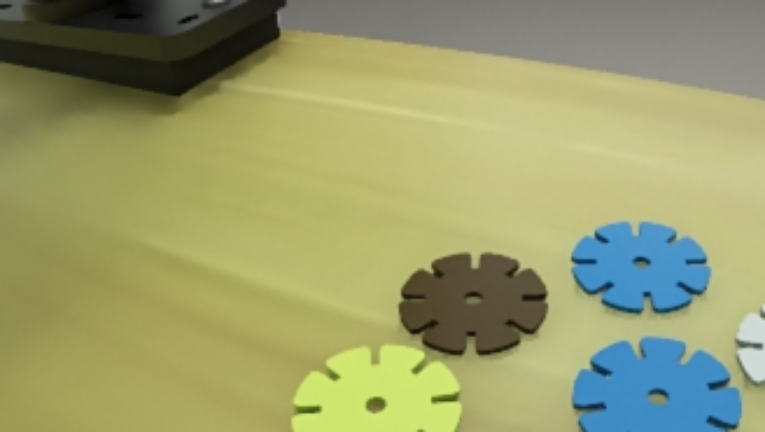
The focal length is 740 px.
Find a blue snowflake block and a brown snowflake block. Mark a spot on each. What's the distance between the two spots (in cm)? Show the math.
Blue snowflake block: at (656, 281), depth: about 16.3 cm
Brown snowflake block: at (446, 290), depth: about 16.5 cm
Gap across the image: about 4.8 cm
Depth gap = 16.5 - 16.3 = 0.2 cm
Total distance = sqrt(gap across the image^2 + depth gap^2) = sqrt(4.8^2 + 0.2^2) = 4.8 cm
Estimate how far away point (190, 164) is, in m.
0.224
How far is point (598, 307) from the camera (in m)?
0.160
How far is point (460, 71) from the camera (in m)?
0.270
